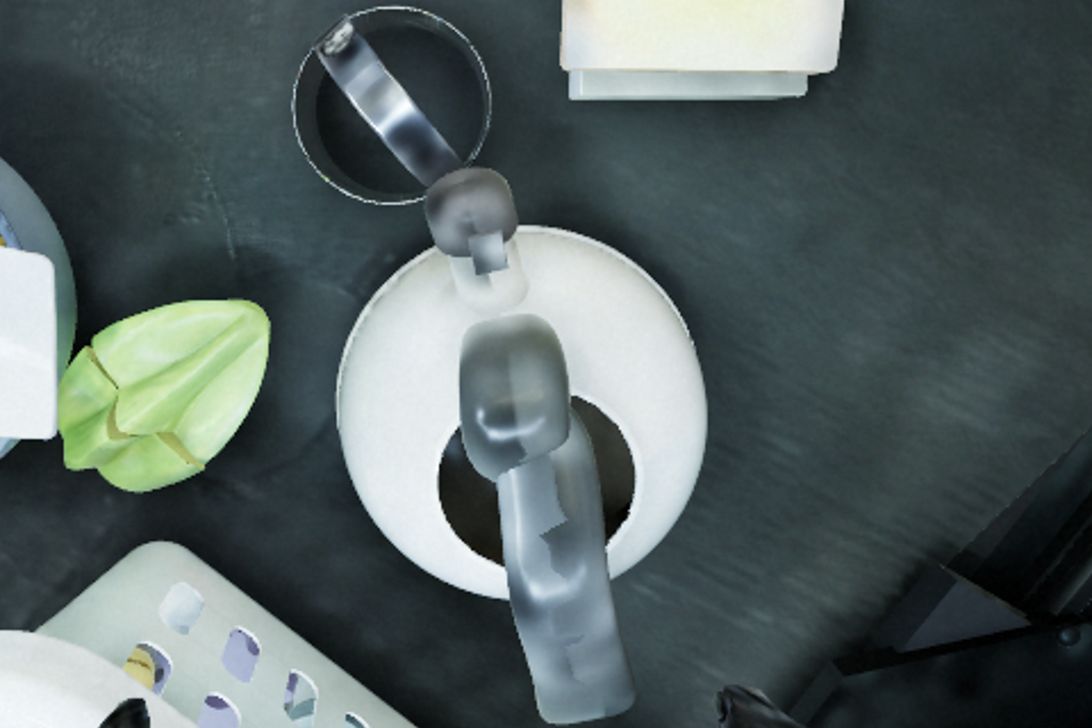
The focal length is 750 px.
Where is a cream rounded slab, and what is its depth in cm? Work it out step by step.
Location: (692, 3)
Opposite edges: (562, 20), (841, 24)
Apparent size = √((841 - 562)² + (24 - 20)²) = 279 px
Real size ≈ 7.8 cm
Depth = focal length · real size / apparent size = 750 · 7.8 / 279 = 21.0 cm
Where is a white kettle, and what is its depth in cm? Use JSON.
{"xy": [547, 365], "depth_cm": 14.5}
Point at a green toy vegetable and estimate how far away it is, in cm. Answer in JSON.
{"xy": [96, 412], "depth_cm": 23.4}
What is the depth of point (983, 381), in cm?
26.5
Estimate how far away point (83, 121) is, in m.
0.25
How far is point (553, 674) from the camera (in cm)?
15.6
